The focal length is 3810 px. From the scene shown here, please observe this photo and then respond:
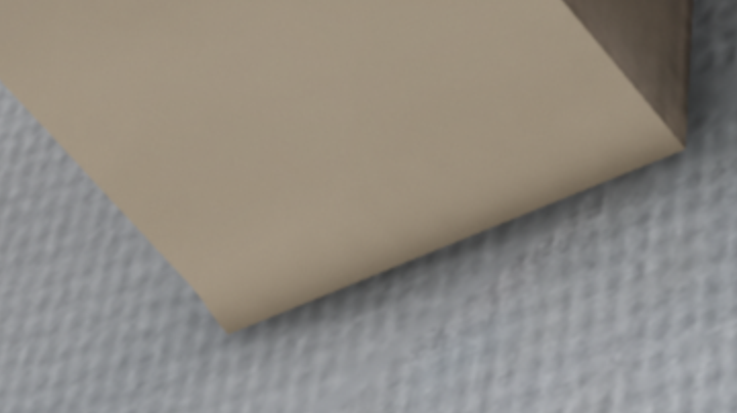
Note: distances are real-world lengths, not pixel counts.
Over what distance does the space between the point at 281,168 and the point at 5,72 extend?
0.08 m

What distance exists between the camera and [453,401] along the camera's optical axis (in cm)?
101.4

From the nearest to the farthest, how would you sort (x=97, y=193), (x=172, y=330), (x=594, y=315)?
(x=594, y=315), (x=172, y=330), (x=97, y=193)

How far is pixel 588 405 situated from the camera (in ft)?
3.21

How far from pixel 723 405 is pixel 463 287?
0.12 m

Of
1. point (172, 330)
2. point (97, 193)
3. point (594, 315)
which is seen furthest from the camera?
point (97, 193)

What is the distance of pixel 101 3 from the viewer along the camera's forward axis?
1018 millimetres

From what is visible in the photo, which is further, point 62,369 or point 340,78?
point 62,369

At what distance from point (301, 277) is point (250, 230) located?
0.02m

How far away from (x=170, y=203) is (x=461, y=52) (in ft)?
0.34

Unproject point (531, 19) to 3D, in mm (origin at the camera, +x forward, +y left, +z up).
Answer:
(1007, -43, 49)

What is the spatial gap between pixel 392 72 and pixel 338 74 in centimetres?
1.5

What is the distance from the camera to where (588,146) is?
3.399ft

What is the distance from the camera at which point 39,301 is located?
1178 mm

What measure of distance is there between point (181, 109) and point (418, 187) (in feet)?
0.23

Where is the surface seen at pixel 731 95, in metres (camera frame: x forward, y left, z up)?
(1.037, -0.099, 0.030)

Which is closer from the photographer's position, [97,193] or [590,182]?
[590,182]

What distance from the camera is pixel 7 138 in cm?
126.5

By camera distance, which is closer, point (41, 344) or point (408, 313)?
point (408, 313)

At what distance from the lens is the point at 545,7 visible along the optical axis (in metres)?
1.00

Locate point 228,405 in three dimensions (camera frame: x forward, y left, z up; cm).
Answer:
(107.6, 4.0, -5.6)

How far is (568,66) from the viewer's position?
1.02 metres

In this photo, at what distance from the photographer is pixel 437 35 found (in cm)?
101.5
